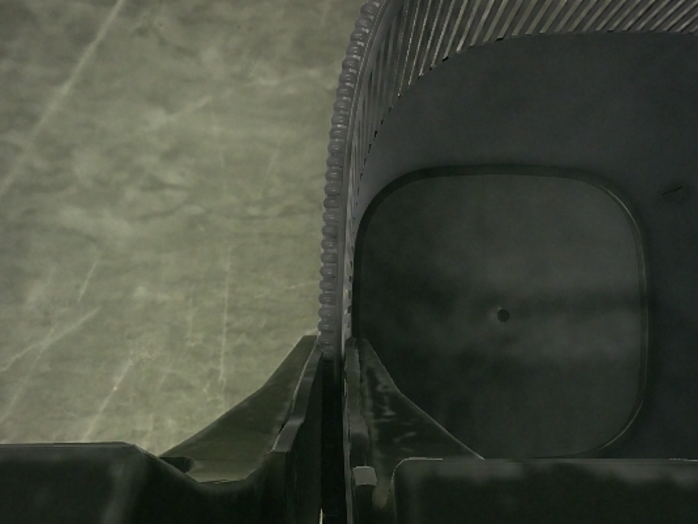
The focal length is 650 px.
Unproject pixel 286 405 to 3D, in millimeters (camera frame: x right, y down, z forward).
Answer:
(-10, 22, 99)

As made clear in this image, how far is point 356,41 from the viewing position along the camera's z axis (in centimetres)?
13.4

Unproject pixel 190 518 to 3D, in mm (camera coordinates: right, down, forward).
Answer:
(-11, 18, 45)

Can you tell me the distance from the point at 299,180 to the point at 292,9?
0.382 feet

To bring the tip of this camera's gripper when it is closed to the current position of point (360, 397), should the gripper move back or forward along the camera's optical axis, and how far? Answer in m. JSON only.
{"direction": "back", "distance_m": 0.039}

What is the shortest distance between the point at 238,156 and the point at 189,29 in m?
0.092

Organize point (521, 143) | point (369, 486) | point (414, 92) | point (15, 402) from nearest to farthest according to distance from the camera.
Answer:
point (369, 486) < point (414, 92) < point (521, 143) < point (15, 402)

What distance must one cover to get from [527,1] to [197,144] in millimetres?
270

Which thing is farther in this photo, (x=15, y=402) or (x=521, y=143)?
(x=15, y=402)

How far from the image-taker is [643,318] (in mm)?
440

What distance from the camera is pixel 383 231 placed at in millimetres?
432

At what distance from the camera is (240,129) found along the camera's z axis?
0.434 m

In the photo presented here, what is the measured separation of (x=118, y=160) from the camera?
42.8 centimetres

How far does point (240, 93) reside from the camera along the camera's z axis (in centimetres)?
43.5

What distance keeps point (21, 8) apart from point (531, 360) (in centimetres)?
41.0

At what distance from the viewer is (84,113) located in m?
0.429

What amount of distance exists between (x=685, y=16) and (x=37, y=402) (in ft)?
1.349

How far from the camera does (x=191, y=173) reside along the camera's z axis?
431mm

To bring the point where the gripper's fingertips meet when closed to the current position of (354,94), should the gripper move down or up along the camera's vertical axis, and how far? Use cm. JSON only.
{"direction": "up", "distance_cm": 5.0}

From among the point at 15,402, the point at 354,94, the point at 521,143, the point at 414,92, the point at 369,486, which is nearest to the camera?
the point at 369,486

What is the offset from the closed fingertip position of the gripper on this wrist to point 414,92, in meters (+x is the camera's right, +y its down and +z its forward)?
(0.029, -0.081, 0.107)

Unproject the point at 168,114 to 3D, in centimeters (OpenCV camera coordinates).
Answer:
(-12.0, -9.8, 43.2)

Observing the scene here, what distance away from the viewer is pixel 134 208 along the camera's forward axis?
42.7cm

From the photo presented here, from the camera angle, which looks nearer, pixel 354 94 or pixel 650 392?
pixel 354 94

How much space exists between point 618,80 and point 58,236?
34.4cm

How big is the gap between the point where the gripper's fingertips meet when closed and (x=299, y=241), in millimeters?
292

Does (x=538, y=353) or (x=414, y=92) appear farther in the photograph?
(x=538, y=353)
